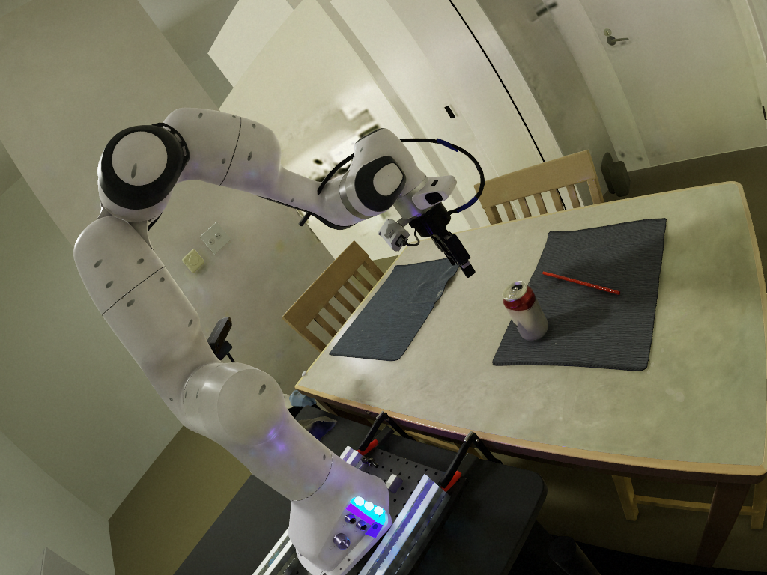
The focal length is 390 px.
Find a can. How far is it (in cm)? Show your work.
Pixel: (514, 294)
Edge pixels: (511, 318), (539, 304)
Size in pixels = √((539 − 511)² + (318 − 304)²) = 31 px
True size ≈ 6.1 cm
Distance = focal length × true size / size in pixels = 390 × 6.1 / 31 = 76.7 cm
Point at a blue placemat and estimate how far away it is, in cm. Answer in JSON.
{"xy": [573, 310], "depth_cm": 74.6}
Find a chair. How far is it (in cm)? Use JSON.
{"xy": [349, 261], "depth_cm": 151.7}
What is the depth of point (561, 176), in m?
1.069
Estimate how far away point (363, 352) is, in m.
1.119
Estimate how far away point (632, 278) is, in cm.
69.5
